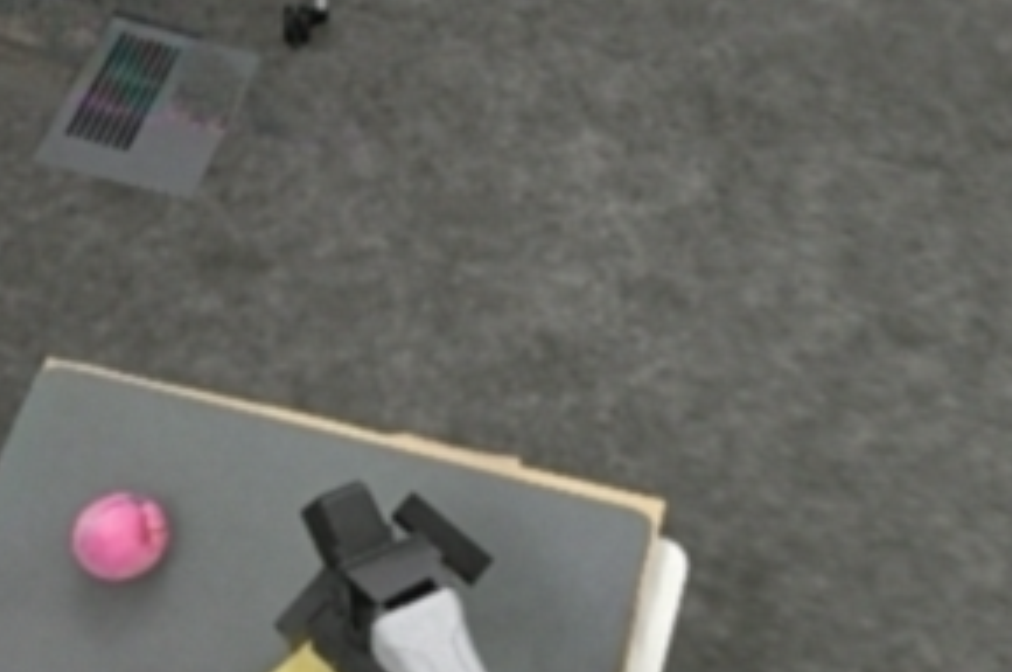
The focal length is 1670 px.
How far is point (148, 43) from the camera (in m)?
2.859
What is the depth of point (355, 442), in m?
1.668
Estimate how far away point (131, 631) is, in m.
1.521
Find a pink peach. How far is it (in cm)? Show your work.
Position in the image: (120, 544)
Edges: (87, 568), (152, 504)
Apparent span = sqrt((152 - 87)**2 + (568 - 504)**2) = 91 px
True span ~ 7.8 cm
Distance = focal length * true span / apparent span = 1670 * 7.8 / 91 = 143.1 cm
